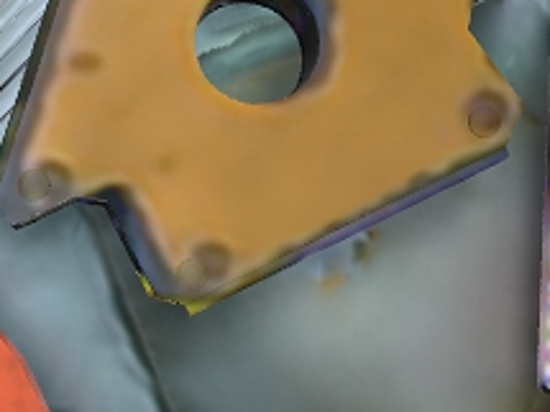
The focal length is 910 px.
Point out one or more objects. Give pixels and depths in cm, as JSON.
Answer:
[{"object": "yellow-orange welding magnet", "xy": [170, 159], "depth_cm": 20.6}]

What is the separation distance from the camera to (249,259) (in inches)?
8.18

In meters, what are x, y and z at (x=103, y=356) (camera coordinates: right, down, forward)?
(-0.041, 0.036, 0.214)

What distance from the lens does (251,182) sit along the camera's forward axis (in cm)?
21.0

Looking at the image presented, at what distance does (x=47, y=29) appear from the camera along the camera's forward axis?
0.665 ft

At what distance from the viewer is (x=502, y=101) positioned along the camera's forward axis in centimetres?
22.5

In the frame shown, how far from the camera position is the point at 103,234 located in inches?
8.56

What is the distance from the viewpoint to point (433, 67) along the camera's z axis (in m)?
0.22

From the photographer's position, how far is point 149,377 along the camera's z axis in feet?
0.71

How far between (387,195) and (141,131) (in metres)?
0.06

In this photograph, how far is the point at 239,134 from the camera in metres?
0.21

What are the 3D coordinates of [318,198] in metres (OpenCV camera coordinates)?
(0.009, -0.002, 0.213)
